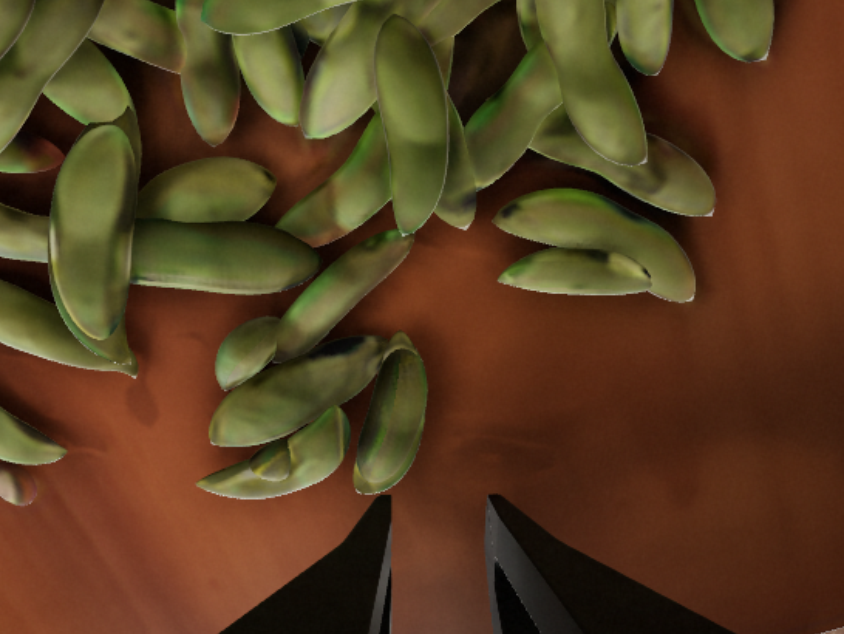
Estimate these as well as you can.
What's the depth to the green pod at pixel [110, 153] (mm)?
129 millimetres
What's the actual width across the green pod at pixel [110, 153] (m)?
0.015 metres
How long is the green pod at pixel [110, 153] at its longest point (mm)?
42 millimetres
